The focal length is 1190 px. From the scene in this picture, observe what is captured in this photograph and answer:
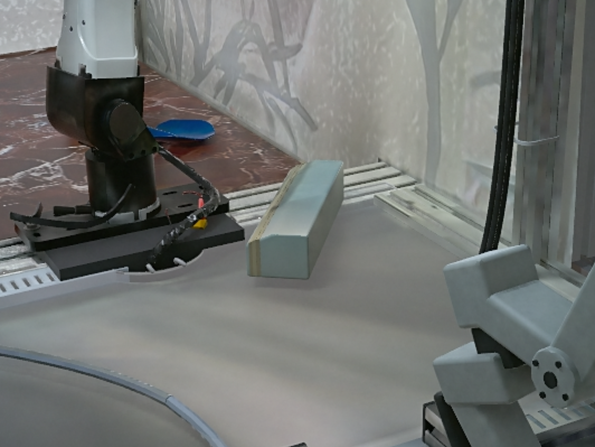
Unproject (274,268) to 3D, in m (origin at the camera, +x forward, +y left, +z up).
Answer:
(1.047, 0.020, -0.039)

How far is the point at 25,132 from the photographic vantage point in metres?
1.457

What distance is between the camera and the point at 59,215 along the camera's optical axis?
114.9 centimetres

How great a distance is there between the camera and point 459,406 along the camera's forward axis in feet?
2.022

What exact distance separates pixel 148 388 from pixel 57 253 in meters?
0.262

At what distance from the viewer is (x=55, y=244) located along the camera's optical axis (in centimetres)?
109.2

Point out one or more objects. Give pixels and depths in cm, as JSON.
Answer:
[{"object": "light blue rectangular block", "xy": [313, 198], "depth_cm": 111.0}]

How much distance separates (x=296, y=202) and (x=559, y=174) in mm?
237

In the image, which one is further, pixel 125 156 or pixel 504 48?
pixel 125 156

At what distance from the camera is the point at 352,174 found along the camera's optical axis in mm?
1308

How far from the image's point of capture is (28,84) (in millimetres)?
1651

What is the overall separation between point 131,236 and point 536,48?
0.403 meters

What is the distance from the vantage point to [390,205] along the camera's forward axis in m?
1.201

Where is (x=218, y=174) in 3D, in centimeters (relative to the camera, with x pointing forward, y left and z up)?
(130.6, 8.6, 5.4)

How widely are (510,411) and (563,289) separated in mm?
425

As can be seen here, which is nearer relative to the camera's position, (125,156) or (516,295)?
(516,295)

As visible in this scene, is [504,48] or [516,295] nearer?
[516,295]

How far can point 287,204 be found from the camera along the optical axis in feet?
3.613
